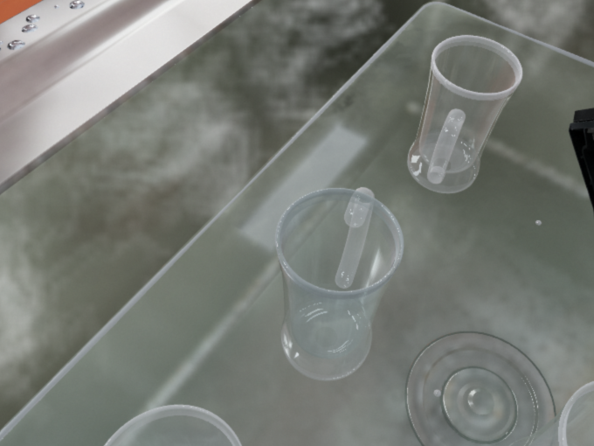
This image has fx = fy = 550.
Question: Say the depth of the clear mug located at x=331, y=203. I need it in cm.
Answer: 34.3

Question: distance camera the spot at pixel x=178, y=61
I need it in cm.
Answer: 25.3

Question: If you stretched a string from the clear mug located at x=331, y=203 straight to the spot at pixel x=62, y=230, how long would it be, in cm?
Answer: 15.8

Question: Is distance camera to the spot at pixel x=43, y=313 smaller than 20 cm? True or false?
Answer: false

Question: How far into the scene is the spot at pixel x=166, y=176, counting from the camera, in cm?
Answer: 28.8

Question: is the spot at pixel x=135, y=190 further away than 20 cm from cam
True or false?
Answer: true

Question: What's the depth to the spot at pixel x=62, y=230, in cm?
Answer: 24.4

